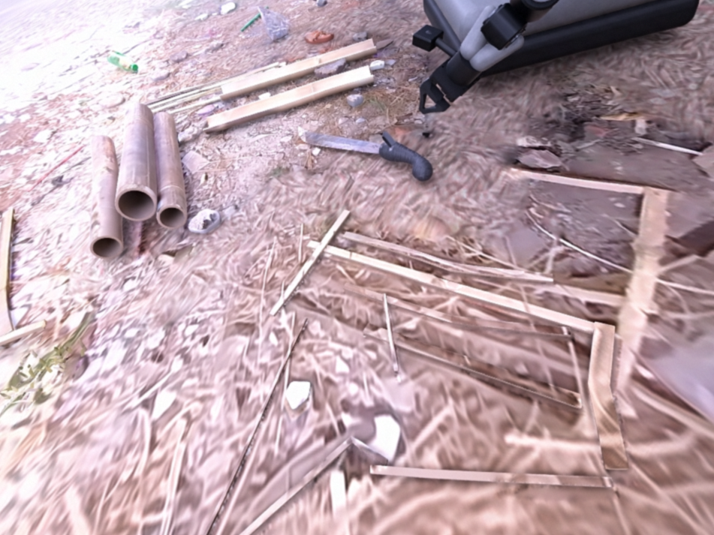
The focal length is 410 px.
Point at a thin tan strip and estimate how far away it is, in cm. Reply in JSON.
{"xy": [610, 453], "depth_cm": 46.2}
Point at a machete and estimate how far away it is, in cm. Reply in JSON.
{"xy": [421, 166], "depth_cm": 82.5}
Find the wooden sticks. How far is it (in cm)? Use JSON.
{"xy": [2, 285], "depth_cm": 99.8}
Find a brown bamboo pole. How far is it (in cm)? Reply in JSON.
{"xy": [103, 247], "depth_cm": 95.4}
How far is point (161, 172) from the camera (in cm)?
101.0
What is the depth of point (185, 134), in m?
1.25
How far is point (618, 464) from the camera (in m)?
0.45
